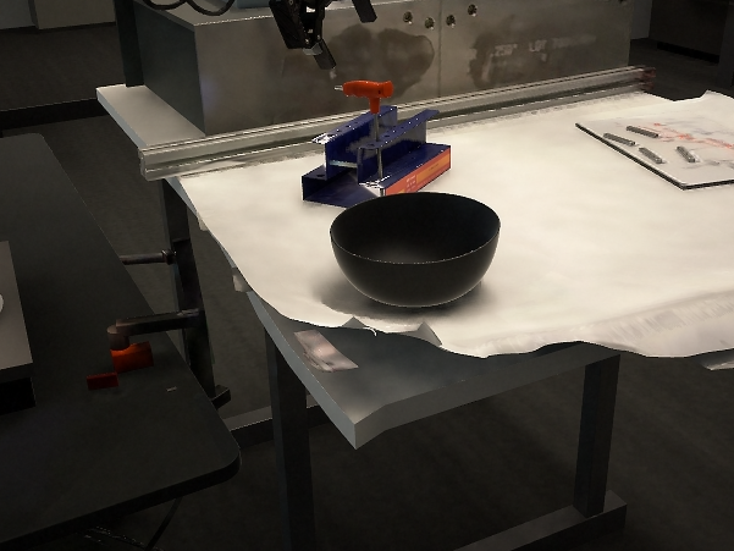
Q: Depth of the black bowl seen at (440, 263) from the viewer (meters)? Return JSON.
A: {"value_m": 0.8}
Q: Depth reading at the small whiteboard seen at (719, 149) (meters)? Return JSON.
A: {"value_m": 1.3}
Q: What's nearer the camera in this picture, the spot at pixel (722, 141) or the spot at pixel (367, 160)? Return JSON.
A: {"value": "spot at pixel (367, 160)"}
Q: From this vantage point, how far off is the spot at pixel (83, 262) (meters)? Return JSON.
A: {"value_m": 1.0}
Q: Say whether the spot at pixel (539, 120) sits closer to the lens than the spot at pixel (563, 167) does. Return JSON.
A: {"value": false}
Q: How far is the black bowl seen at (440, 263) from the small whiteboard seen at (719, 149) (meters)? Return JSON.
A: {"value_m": 0.6}
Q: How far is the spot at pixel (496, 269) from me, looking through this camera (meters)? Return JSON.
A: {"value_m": 0.9}
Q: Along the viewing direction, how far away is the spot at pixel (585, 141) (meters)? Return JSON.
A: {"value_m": 1.3}
